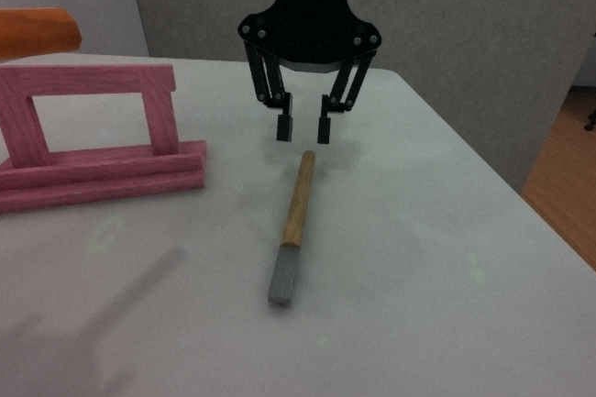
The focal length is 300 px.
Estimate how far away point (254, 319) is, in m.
0.122
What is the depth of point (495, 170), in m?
1.115
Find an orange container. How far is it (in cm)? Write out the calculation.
Location: (27, 38)
Endpoints: (28, 8), (31, 56)
Apparent size = √((31 − 28)² + (56 − 8)²) = 48 px
Actual size ≈ 1.1 cm
Depth = focal length × actual size ÷ apparent size = 300 × 1.1 ÷ 48 = 6.9 cm
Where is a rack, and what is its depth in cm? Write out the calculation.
Location: (69, 175)
Endpoints: (92, 64), (93, 202)
Apparent size = √((93 − 92)² + (202 − 64)²) = 138 px
Actual size ≈ 8.4 cm
Depth = focal length × actual size ÷ apparent size = 300 × 8.4 ÷ 138 = 18.3 cm
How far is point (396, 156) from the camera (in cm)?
25.3
